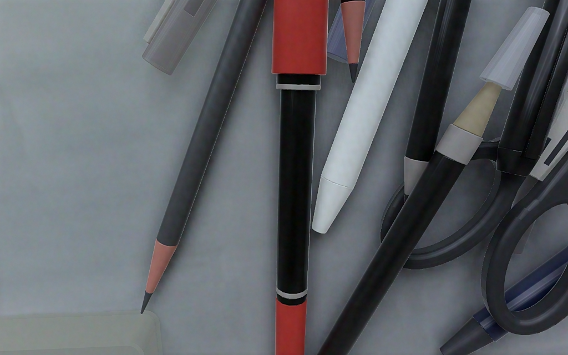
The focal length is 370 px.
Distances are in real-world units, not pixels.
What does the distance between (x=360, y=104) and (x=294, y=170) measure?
0.089 feet

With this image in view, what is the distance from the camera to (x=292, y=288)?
4.65 inches

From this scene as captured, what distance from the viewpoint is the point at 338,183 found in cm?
11.2

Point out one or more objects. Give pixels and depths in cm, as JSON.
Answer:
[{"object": "clear pen", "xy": [187, 14], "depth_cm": 10.1}, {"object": "white pen", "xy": [366, 108], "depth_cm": 10.7}, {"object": "black pencil", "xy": [355, 8], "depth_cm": 9.7}]

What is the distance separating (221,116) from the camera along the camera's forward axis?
11.0 cm

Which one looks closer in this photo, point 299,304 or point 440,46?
point 440,46

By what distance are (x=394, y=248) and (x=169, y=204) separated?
7.1 cm

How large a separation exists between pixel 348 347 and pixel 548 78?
100mm

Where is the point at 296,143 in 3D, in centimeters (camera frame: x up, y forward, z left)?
(1.0, 10.7, -0.4)

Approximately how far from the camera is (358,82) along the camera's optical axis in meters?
0.109

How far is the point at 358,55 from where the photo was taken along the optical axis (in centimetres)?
10.2

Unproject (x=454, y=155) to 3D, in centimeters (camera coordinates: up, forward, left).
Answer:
(0.6, 10.0, -4.6)

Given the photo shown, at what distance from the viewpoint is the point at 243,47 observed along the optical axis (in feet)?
0.347

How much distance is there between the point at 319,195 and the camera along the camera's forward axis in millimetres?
117

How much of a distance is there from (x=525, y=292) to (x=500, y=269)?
0.022 metres

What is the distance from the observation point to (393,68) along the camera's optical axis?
0.105 meters

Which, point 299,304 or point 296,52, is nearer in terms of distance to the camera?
point 296,52
